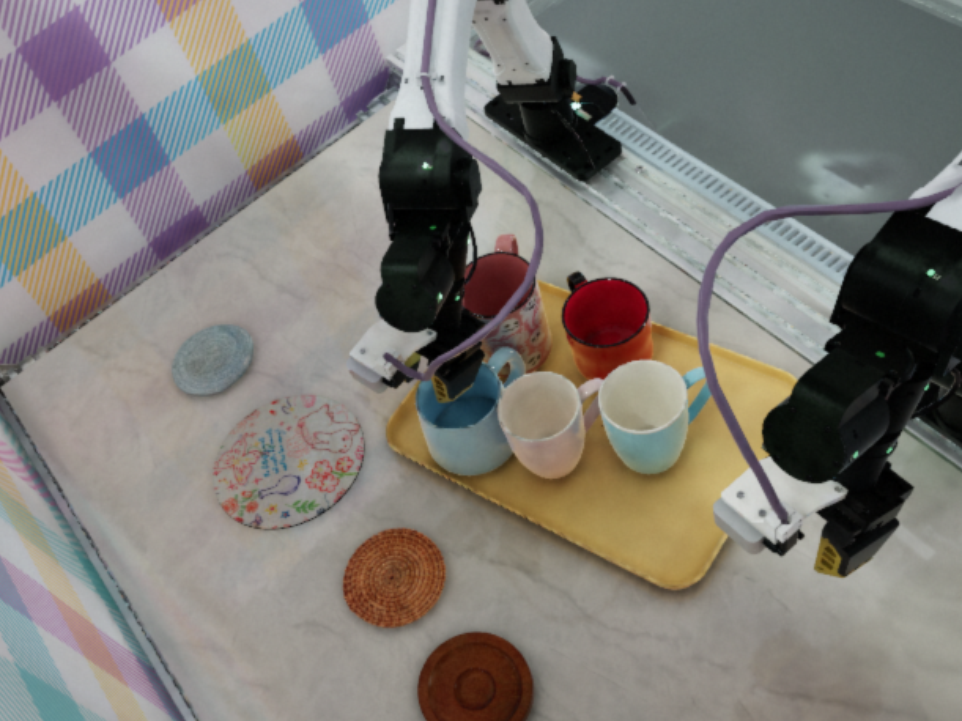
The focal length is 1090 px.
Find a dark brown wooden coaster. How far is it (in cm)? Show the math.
Position in the image: (463, 688)
Edges: (417, 690), (533, 690)
Apparent size = 533 - 417 = 116 px
Physical size: about 11.1 cm
Distance = focal length * physical size / apparent size = 1090 * 11.1 / 116 = 104.3 cm
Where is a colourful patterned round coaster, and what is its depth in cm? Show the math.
Position in the image: (317, 441)
Edges: (217, 497), (360, 425)
Apparent size = sqrt((360 - 217)^2 + (497 - 425)^2) = 160 px
Physical size: about 18.3 cm
Distance = focal length * physical size / apparent size = 1090 * 18.3 / 160 = 124.7 cm
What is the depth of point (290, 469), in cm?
124.1
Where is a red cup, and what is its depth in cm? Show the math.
Position in the image: (606, 337)
Edges: (563, 327), (651, 321)
Apparent size = sqrt((651 - 563)^2 + (327 - 321)^2) = 88 px
Physical size: about 8.8 cm
Distance = focal length * physical size / apparent size = 1090 * 8.8 / 88 = 109.0 cm
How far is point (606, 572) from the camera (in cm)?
106.8
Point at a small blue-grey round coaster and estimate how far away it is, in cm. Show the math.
Position in the image: (207, 348)
Edges: (181, 390), (243, 329)
Apparent size = sqrt((243 - 181)^2 + (390 - 329)^2) = 87 px
Physical size: about 10.9 cm
Distance = focal length * physical size / apparent size = 1090 * 10.9 / 87 = 136.6 cm
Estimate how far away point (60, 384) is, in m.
1.424
